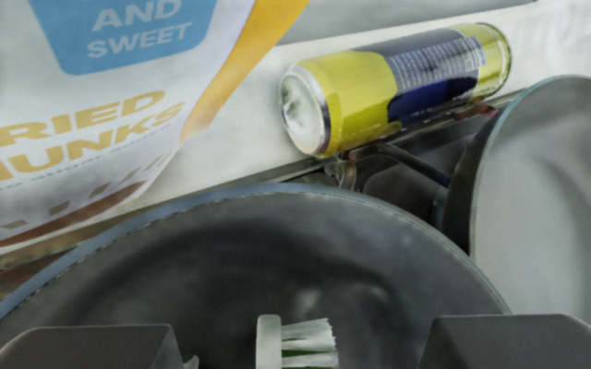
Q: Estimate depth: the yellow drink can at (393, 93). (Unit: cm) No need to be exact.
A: 20
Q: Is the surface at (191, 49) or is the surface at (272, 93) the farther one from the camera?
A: surface at (272, 93)
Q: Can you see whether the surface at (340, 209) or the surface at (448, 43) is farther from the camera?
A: surface at (448, 43)
